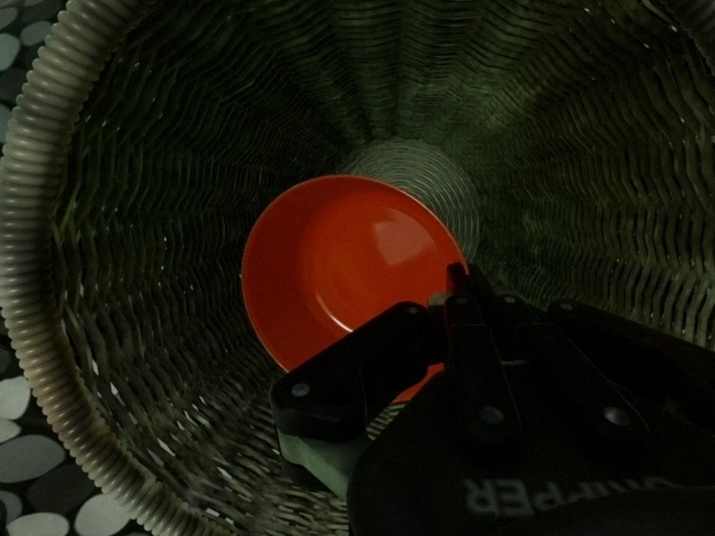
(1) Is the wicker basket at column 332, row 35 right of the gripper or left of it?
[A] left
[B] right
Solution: A
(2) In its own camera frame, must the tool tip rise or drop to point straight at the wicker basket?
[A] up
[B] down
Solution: A
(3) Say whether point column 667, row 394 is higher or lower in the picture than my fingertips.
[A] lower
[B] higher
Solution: A
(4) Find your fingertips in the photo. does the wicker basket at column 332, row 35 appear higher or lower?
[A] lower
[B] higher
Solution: B
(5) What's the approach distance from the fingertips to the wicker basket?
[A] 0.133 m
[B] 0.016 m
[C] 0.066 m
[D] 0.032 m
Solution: D
